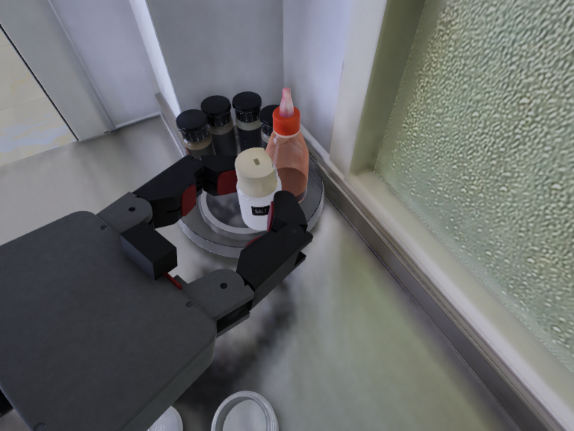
The straight-line distance between the beige cap at 257,171 and the clear jar at 230,407 is 0.236 metres.
From the lens, pixel 311,324 is about 0.389 metres away.
As the crow flies, pixel 202,273 to pixel 471,393 is 0.335 metres.
Of the two, the clear jar at 230,407 and pixel 16,268, the farther is the clear jar at 230,407.
